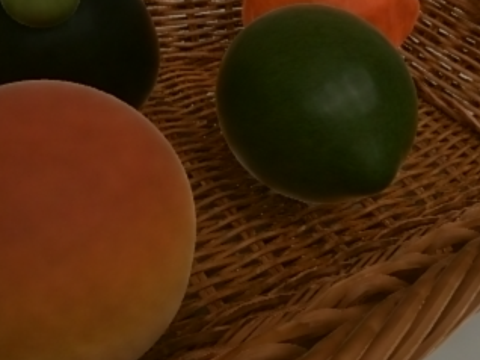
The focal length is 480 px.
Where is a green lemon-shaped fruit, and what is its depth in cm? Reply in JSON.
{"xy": [328, 111], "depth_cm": 12.4}
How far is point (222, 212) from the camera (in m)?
0.16
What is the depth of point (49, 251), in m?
0.08
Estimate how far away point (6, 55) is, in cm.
12.5
